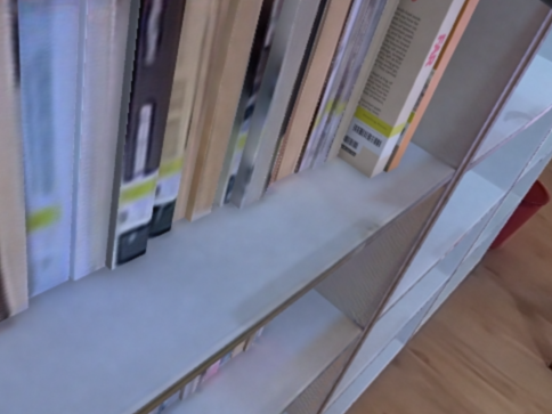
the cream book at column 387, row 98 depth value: 49.5 cm
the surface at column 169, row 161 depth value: 35.4 cm
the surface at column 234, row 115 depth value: 39.2 cm
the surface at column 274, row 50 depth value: 36.6 cm
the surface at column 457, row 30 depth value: 46.7 cm
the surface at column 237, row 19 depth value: 32.1 cm
